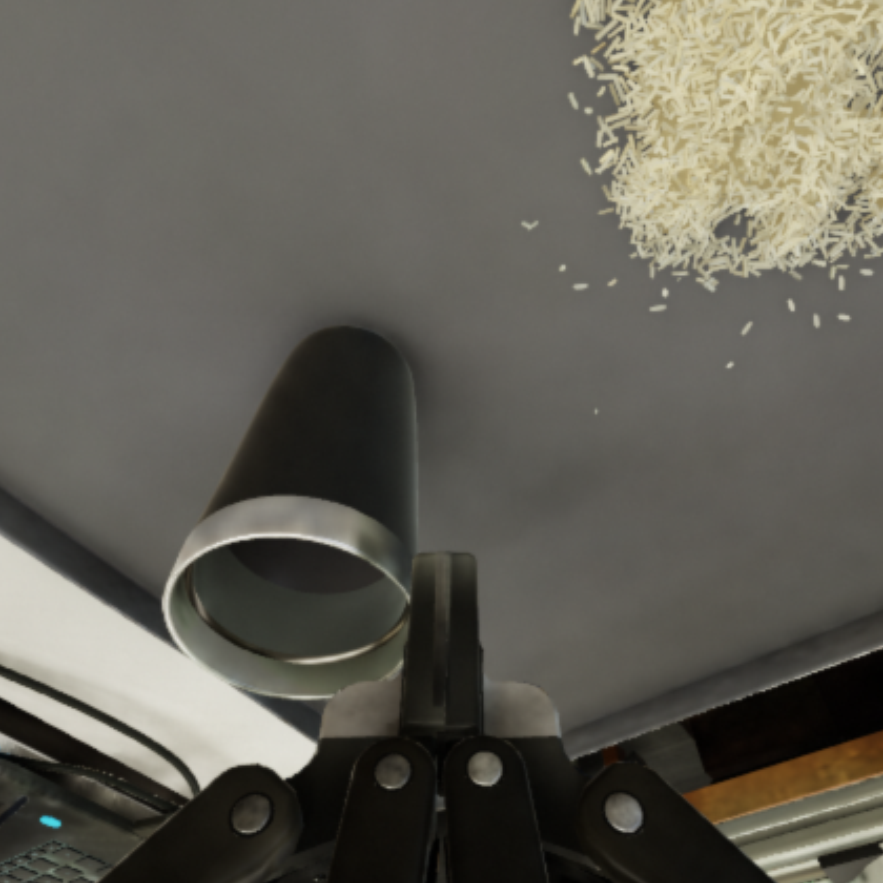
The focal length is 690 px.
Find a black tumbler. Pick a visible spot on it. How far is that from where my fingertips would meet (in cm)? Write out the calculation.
Where the fingertips would meet: pixel (444, 597), depth ≈ 13.9 cm
Black tumbler: pixel (307, 623), depth ≈ 24.0 cm
Ahead = object depth - fingertip depth = 24.0 - 13.9 = 10.1 cm
Right of the fingertips ≈ -5.0 cm
Down from the fingertips ≈ 3.2 cm
Distance = √(ahead² + right² + down²) = √(10.1² + (-5.0)² + 3.2²) = 11.7 cm
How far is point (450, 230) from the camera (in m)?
0.275
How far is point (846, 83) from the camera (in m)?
0.240
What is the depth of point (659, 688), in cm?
45.8
